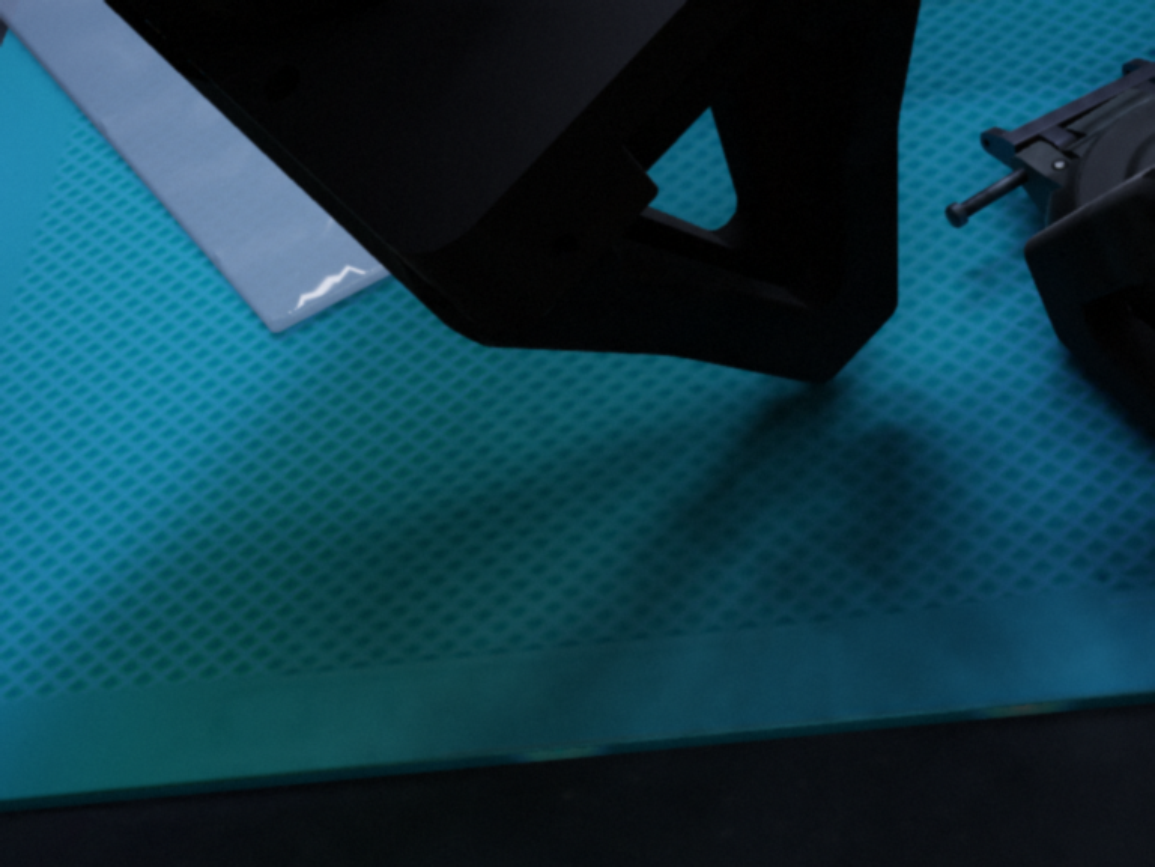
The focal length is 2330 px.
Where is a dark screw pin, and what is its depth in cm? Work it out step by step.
Location: (957, 220)
Edges: (947, 219), (1028, 177)
Span in the image = √((1028 - 947)² + (219 - 177)²) = 91 px
Actual span ≈ 1.2 cm
Distance = focal length × actual span / span in the image = 2330 × 1.2 / 91 = 30.7 cm
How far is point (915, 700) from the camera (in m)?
0.263
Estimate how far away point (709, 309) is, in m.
0.261
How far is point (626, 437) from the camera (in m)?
0.303
